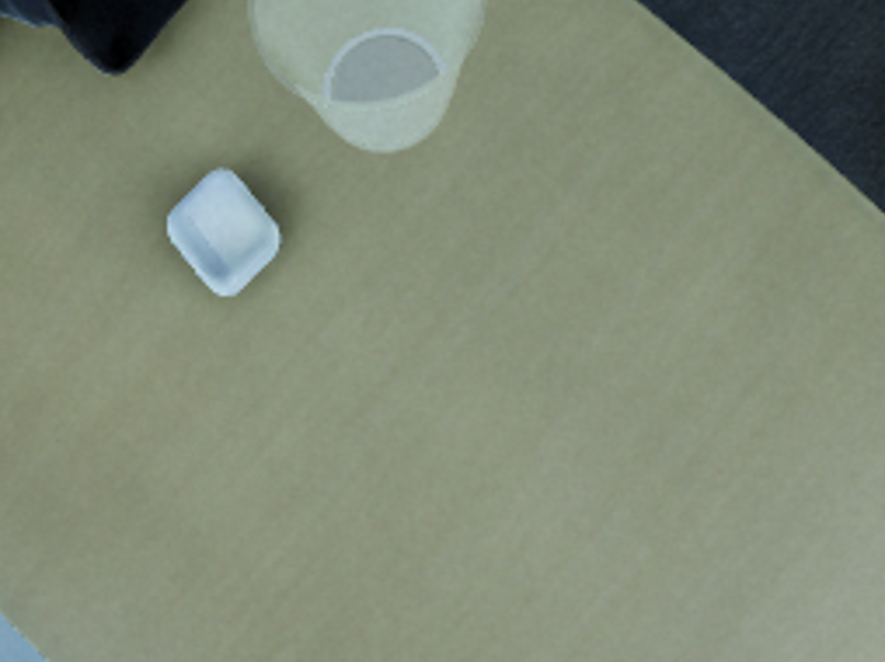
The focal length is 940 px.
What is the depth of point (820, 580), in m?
0.442
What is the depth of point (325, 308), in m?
0.437
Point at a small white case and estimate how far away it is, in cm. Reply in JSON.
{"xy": [207, 214], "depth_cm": 41.6}
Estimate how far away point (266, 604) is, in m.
0.420
